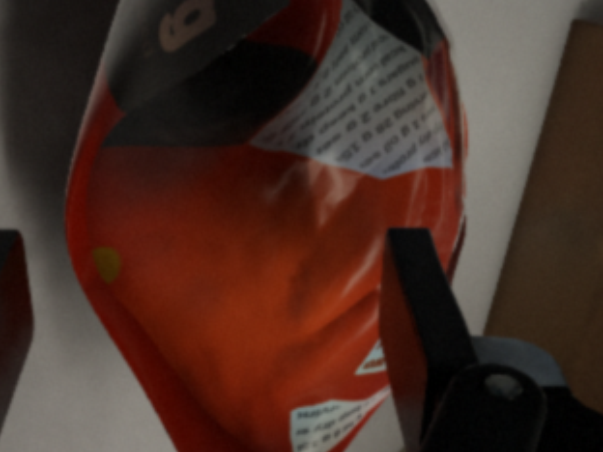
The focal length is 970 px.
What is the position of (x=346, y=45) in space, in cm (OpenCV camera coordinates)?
(0.8, -3.2, 17.2)

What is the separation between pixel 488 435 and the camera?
4.42 inches

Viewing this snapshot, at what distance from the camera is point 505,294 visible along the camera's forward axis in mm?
536

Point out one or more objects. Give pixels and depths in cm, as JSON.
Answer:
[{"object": "red snack bag", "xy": [236, 64], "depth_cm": 14.4}]

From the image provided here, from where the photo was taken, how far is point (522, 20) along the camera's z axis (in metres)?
0.435

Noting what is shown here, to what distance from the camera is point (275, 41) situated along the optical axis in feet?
0.462

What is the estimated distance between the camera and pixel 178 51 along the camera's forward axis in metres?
0.152

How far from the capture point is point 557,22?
475 mm

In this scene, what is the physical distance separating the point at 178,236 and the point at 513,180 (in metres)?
0.342

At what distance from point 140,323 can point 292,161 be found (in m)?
0.055

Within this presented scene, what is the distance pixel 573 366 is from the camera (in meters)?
0.522

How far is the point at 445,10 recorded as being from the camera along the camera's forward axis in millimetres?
364

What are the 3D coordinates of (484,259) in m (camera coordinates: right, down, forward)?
(0.094, 0.017, 0.506)

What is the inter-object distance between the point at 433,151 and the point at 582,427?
0.083 metres
